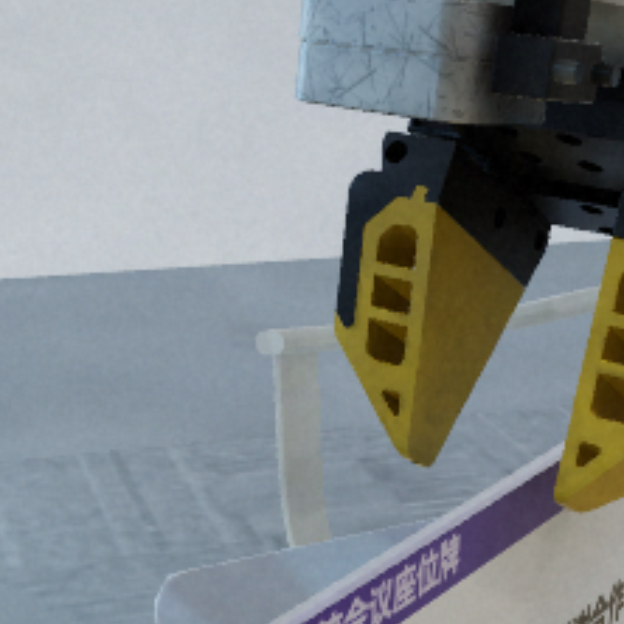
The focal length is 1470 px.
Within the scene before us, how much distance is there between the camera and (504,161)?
37.3cm

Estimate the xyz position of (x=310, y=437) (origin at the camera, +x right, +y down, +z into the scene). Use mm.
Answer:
(-1, 110, 1296)

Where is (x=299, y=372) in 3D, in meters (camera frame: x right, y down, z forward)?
(-0.011, 0.052, 1.276)

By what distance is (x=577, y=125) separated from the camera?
0.332 meters

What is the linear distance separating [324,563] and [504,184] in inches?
35.80

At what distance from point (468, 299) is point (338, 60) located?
0.094 metres

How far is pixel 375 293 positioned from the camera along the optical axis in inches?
14.20

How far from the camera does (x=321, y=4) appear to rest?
0.969 ft

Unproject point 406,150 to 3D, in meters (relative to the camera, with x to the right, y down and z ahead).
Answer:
(0.023, -0.039, 0.365)

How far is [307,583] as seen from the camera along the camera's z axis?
1.212 m

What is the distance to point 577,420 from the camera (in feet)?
1.081

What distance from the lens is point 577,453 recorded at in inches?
12.99

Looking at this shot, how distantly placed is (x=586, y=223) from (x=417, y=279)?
0.063m

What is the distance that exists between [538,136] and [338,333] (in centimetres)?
6.9

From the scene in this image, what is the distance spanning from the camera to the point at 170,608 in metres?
1.204

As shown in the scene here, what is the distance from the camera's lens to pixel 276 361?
1.271 m

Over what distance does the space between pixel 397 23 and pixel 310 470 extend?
1038mm
